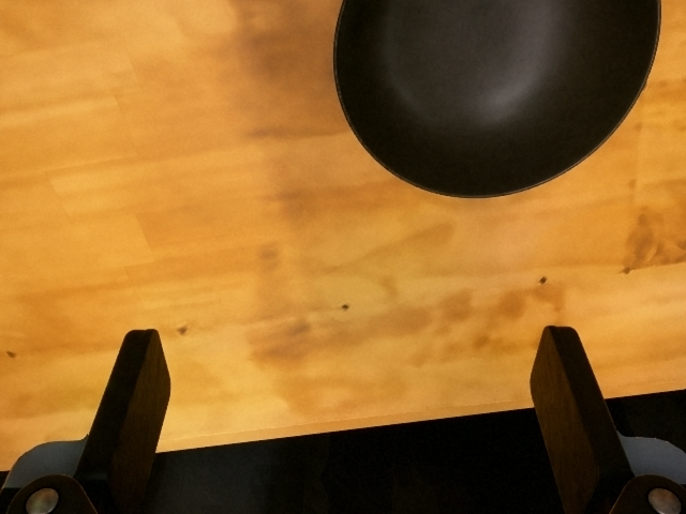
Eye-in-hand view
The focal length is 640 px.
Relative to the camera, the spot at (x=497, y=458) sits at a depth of 61cm.
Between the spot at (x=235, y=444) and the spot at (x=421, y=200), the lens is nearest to the spot at (x=421, y=200).
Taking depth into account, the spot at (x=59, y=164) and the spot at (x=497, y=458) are 47cm apart.
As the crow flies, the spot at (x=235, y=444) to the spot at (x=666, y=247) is 45cm.
